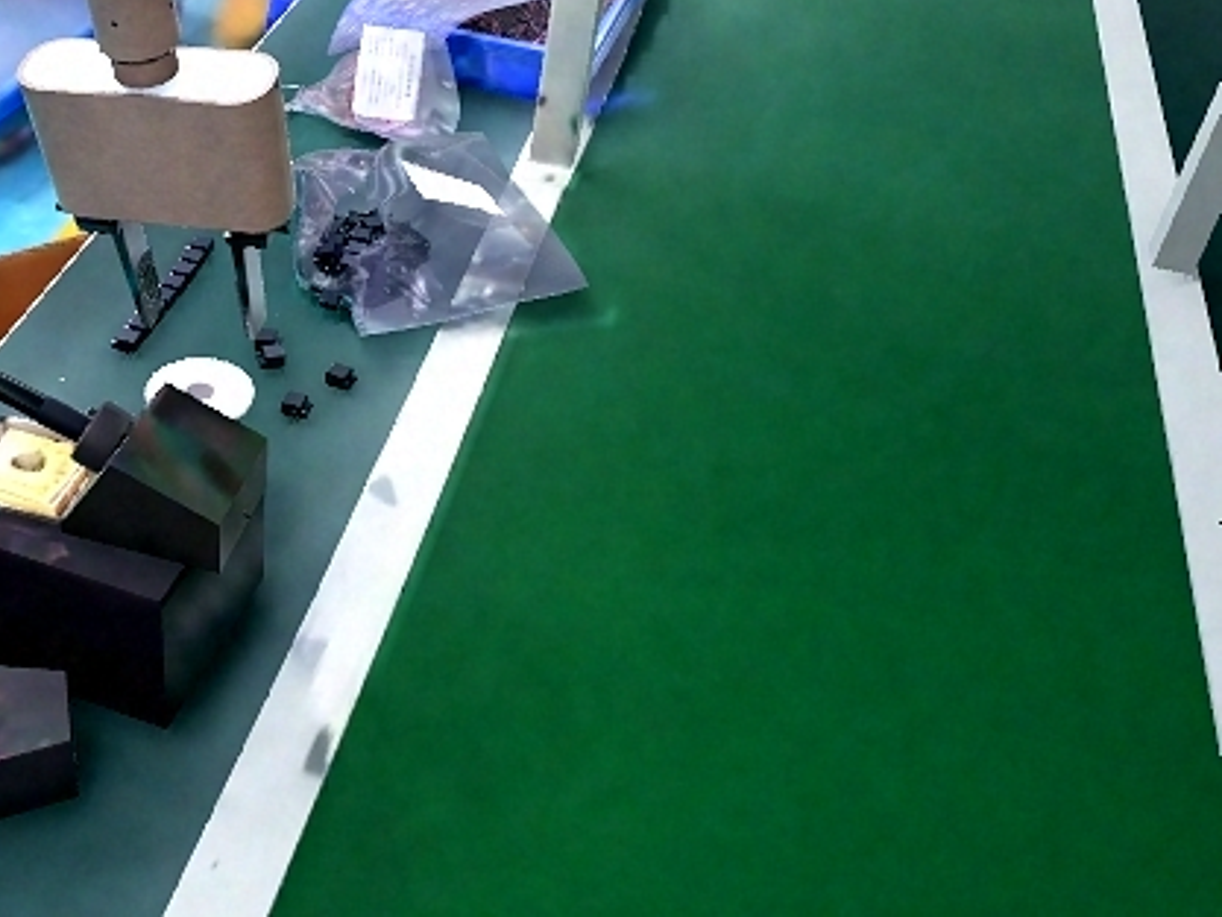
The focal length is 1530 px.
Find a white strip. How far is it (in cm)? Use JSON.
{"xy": [273, 777], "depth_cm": 83.7}
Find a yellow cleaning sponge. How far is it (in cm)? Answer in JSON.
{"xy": [33, 467], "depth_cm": 85.1}
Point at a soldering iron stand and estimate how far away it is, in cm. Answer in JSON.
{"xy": [159, 473], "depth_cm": 79.7}
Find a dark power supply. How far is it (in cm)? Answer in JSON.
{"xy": [24, 748], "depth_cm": 78.5}
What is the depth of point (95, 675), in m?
0.85
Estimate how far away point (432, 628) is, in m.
0.94
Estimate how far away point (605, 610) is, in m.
0.96
